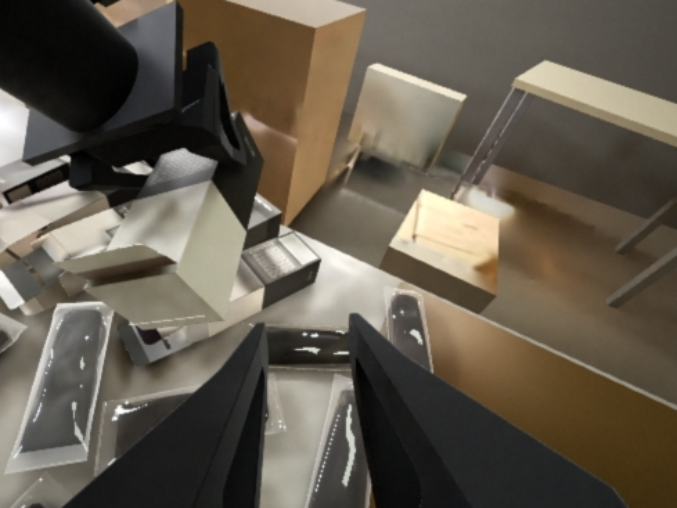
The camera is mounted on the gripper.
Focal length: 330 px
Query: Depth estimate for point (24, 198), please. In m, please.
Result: 0.391 m
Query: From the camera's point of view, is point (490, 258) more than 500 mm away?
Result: yep
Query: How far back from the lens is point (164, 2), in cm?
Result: 122.1 cm
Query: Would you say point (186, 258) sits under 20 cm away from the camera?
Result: yep
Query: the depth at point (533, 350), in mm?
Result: 486 mm
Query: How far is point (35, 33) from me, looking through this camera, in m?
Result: 0.119 m
